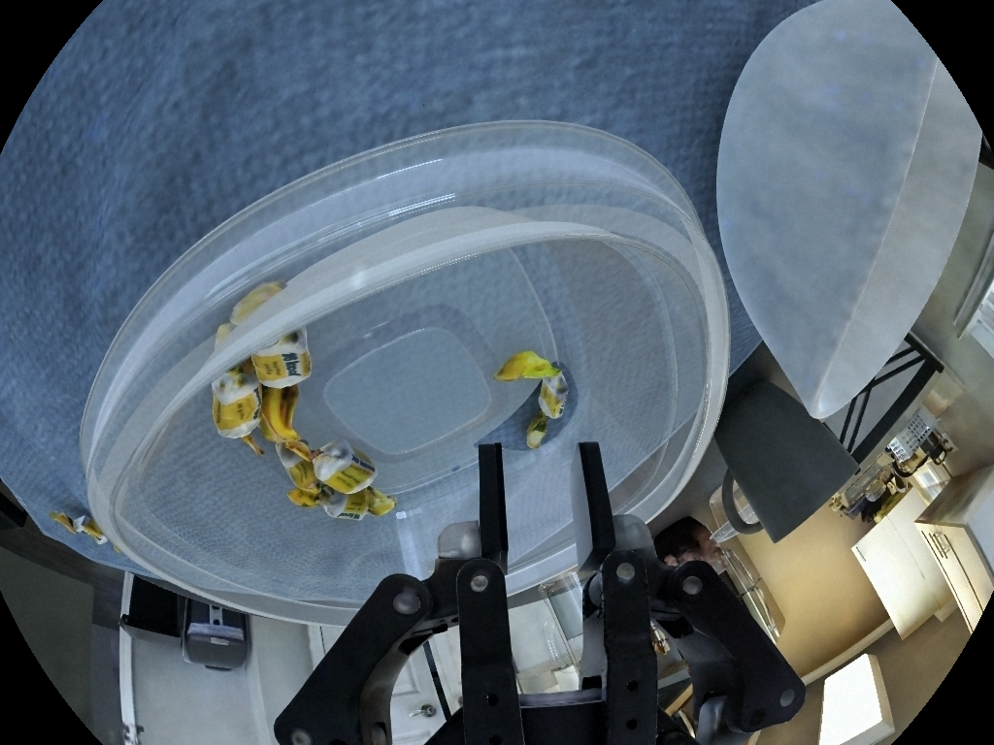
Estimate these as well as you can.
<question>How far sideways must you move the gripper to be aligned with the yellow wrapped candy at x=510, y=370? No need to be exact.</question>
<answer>left by 1 cm</answer>
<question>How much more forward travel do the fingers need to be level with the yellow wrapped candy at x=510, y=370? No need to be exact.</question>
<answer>around 3 cm</answer>
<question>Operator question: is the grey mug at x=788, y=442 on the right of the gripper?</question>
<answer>yes</answer>
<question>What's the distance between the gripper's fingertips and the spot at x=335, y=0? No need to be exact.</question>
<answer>around 14 cm</answer>
